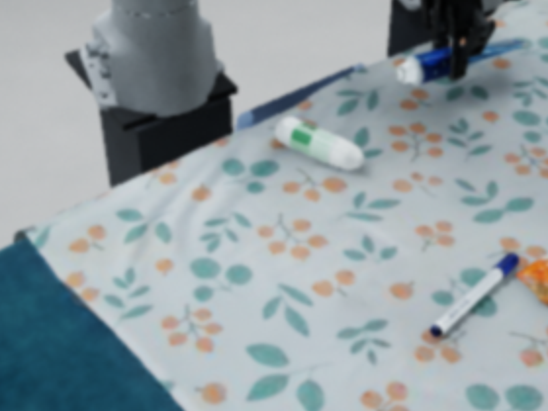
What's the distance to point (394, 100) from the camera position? 54.5 in
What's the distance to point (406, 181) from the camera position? 49.4 in
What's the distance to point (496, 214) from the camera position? 47.5 in
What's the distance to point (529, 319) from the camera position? 42.4 in
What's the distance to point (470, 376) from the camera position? 40.1 in
